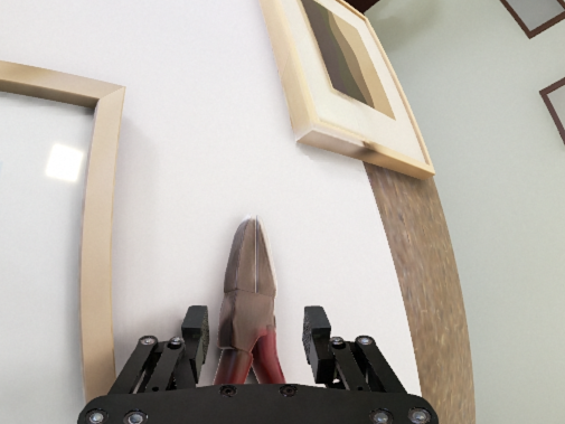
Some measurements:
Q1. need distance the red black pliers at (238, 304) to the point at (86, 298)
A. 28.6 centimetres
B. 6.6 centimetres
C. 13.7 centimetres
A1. B

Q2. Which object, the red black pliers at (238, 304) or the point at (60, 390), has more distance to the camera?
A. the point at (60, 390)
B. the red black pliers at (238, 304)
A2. B

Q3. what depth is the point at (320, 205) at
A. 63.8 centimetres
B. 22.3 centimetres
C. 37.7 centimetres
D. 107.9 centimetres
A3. B

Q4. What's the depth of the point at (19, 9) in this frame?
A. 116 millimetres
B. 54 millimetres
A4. A

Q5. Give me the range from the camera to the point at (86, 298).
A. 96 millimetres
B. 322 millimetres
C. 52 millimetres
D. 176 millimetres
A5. A

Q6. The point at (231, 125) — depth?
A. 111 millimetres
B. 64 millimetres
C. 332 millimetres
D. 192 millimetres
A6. D

